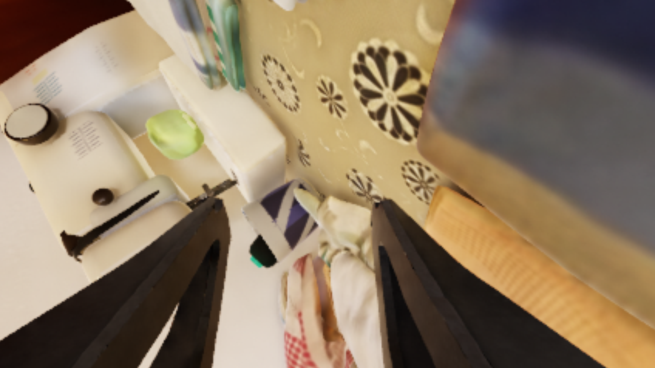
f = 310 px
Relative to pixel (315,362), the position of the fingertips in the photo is higher.
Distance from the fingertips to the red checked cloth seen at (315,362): 37.8 cm.
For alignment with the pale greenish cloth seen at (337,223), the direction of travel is right.
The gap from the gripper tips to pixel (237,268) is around 43.3 cm.
